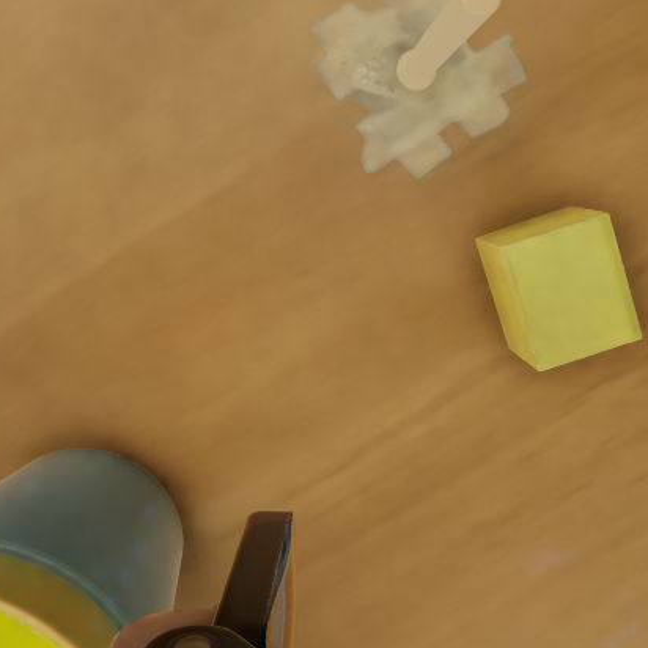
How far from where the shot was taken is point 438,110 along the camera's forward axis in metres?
0.269

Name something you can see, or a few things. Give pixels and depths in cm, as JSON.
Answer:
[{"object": "blue cup", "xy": [71, 499], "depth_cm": 25.3}, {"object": "yellow block", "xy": [560, 279], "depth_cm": 25.0}]

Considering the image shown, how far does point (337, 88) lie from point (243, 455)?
10.8 centimetres

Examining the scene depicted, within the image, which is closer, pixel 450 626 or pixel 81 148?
pixel 81 148

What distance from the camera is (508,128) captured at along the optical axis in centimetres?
26.9

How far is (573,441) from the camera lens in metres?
0.289

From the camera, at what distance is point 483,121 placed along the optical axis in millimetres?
269

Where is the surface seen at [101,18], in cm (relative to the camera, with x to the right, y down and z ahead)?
(-5.7, -7.9, 27.1)

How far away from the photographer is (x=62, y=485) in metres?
0.261

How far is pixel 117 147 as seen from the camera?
27.9 centimetres

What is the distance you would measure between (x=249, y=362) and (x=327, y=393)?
0.95 inches

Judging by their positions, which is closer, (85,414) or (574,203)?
(574,203)

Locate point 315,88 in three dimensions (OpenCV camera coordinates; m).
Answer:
(-0.002, -0.062, 0.271)

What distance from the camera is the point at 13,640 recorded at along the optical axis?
287 mm

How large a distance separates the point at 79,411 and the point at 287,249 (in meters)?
0.078

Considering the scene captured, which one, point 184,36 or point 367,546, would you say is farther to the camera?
point 367,546

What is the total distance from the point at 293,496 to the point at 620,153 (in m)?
0.135

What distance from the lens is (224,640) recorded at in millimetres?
108
